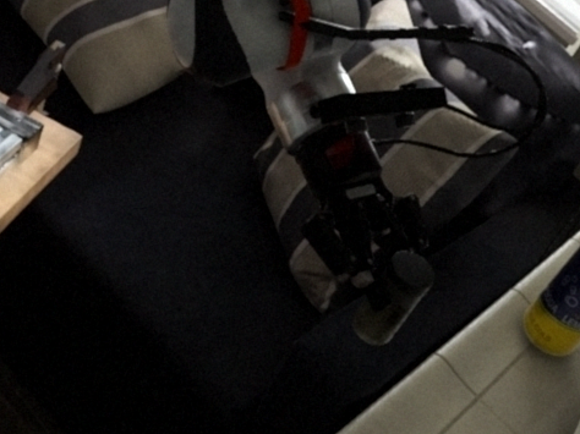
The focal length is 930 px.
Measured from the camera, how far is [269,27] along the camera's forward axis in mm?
807

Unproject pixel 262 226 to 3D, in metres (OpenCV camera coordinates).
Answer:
(-0.045, 0.016, 1.614)

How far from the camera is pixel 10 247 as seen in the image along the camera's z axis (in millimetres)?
1509

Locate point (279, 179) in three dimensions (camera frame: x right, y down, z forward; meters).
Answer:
(-0.015, -0.063, 1.559)

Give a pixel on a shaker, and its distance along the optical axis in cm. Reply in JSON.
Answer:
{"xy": [387, 327], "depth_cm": 88.1}

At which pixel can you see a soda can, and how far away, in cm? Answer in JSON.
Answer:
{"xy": [576, 294], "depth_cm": 82.9}

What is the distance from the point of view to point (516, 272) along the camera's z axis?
1510 mm

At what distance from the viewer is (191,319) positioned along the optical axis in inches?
55.38

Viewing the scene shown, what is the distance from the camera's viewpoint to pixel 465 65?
1.658m

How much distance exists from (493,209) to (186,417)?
28.88 inches

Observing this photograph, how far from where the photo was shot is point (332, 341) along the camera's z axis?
125.3 cm

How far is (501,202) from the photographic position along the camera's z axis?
1.737 metres

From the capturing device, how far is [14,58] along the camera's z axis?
166.8 cm

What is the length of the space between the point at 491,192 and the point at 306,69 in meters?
0.916

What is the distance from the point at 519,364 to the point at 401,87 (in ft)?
0.932
